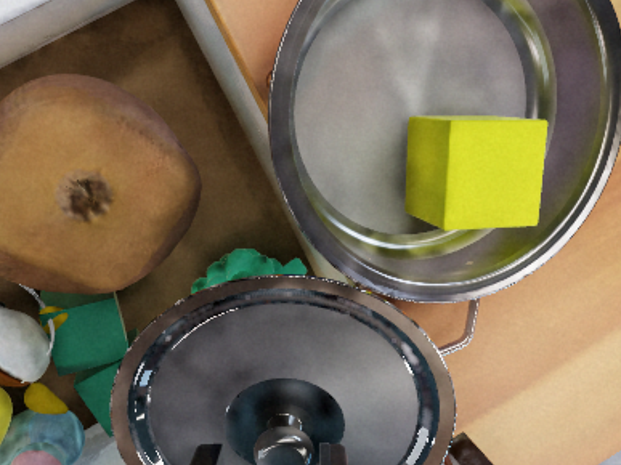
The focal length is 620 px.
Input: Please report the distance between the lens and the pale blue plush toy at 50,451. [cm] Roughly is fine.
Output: 23 cm
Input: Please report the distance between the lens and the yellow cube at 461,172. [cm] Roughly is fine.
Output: 16 cm
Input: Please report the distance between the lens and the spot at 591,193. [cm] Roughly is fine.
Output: 18 cm
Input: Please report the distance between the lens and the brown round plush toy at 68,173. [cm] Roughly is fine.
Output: 20 cm
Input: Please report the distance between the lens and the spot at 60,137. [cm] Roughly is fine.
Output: 19 cm
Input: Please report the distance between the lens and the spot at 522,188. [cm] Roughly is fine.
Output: 17 cm
